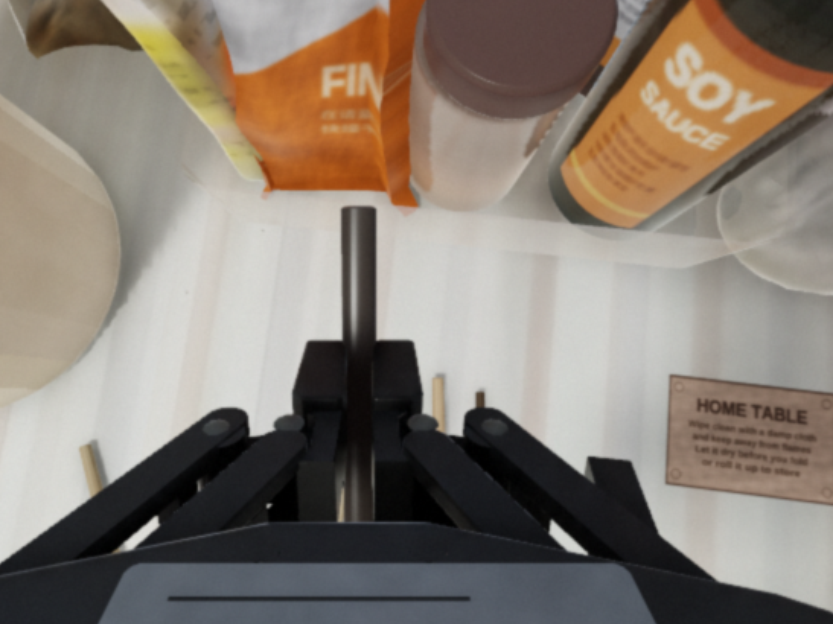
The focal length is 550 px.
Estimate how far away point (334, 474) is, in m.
0.075
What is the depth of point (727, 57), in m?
0.144
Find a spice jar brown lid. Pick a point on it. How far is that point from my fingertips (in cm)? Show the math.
Where the fingertips would meet: at (360, 373), depth ≈ 10.9 cm
Spice jar brown lid: at (503, 69), depth ≈ 16.2 cm
Ahead = object depth − fingertip depth = 16.2 − 10.9 = 5.3 cm
Right of the fingertips ≈ 4.0 cm
Down from the fingertips ≈ -8.2 cm
Total distance = √(ahead² + right² + down²) = √(5.3² + 4.0² + (-8.2)²) = 10.6 cm
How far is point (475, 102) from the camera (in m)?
0.172
